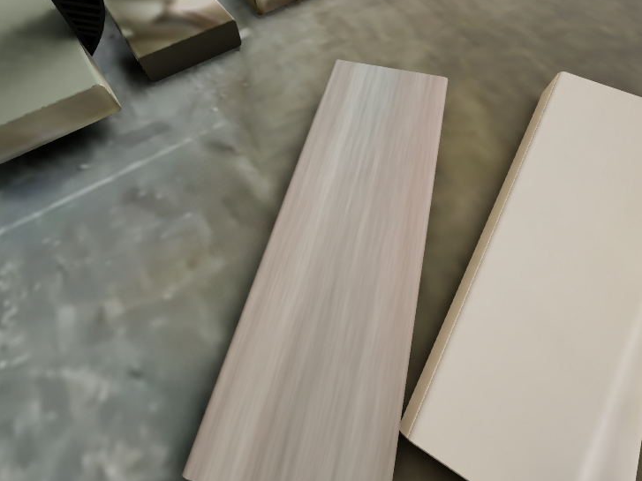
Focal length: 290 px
Q: Who's farther from the camera here, pixel (x=445, y=438) or the block at pixel (x=14, y=93)?
a) the block at pixel (x=14, y=93) b) pixel (x=445, y=438)
A: a
Q: Which would the camera see as farther away: pixel (x=6, y=116) or pixel (x=485, y=455)?
a) pixel (x=6, y=116) b) pixel (x=485, y=455)
A: a
Q: Which of pixel (x=578, y=101) and pixel (x=498, y=379) is at the greater distance from the camera?
a) pixel (x=578, y=101) b) pixel (x=498, y=379)
A: a
